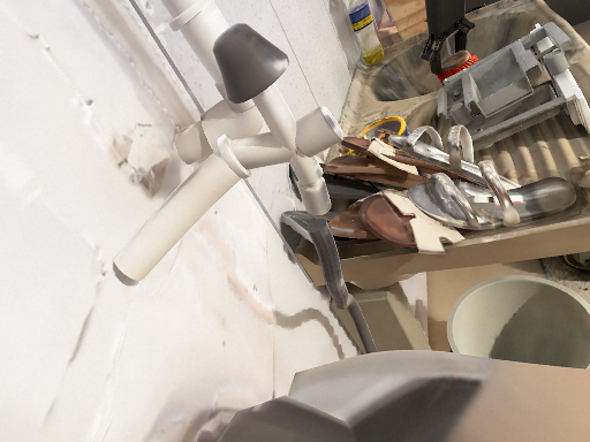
From where the picture was taken, the dark grey hose at <335, 288> is about 37.3 centimetres away.
From where the picture was taken, the silver sandal at <426, 151> is about 63.9 centimetres away.
From where the picture was taken, the detergent bottle at <371, 43> is about 118.2 centimetres away.
From where the picture was taken, the brown sandal at <385, 220> is about 49.9 centimetres away.
